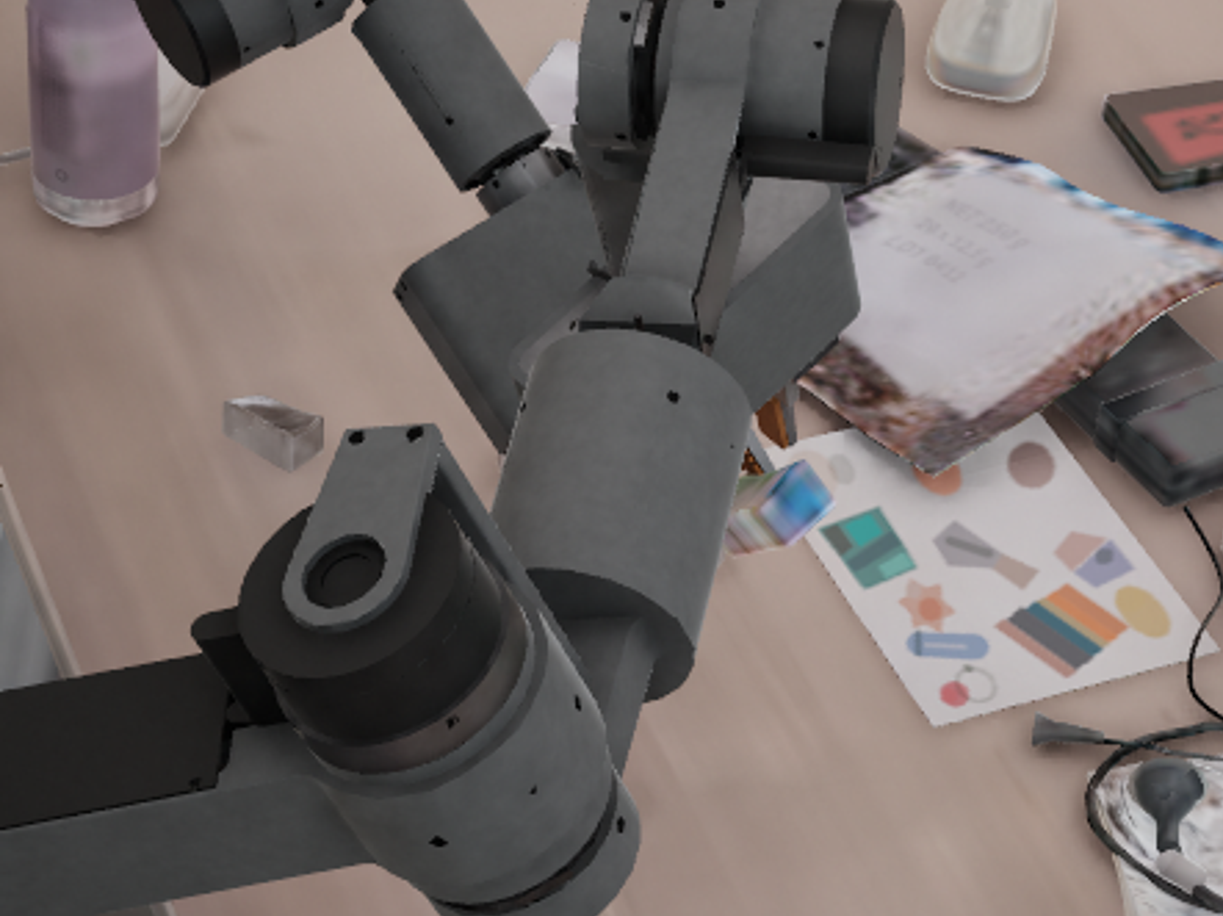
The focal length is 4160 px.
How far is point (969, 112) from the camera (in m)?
2.332
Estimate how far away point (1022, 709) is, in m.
1.953
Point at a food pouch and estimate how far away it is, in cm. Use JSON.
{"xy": [1003, 233], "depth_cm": 219.7}
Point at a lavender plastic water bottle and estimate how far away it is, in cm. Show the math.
Pixel: (112, 170)
Endpoints: (28, 87), (157, 83)
Apparent span = √((157 - 28)² + (87 - 83)²) = 129 px
Real span ≈ 6.5 cm
Distance = focal length · real span / apparent span = 4160 · 6.5 / 129 = 209.6 cm
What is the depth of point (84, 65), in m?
2.104
